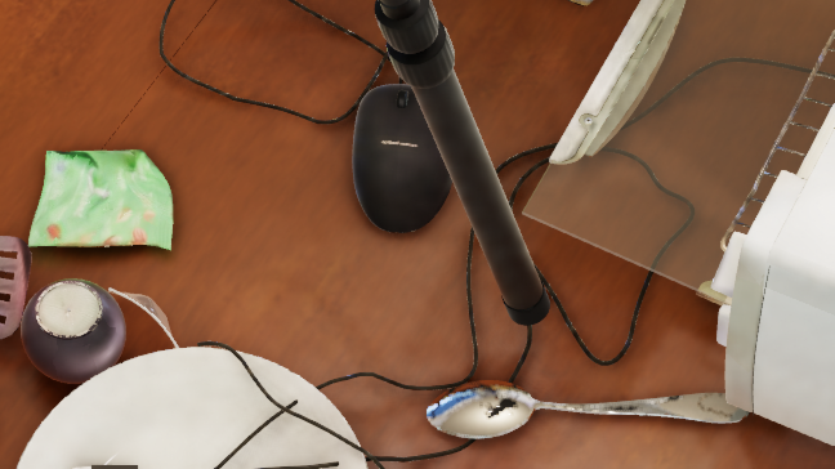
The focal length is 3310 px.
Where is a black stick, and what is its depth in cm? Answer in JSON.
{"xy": [423, 49], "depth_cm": 175.8}
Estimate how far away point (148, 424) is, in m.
2.048
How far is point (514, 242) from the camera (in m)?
1.941
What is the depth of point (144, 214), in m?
2.131
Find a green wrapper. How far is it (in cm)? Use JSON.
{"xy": [116, 211], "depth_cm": 213.1}
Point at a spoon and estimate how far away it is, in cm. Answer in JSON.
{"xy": [485, 402], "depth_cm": 203.3}
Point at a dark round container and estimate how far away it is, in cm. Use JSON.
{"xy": [83, 325], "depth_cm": 203.3}
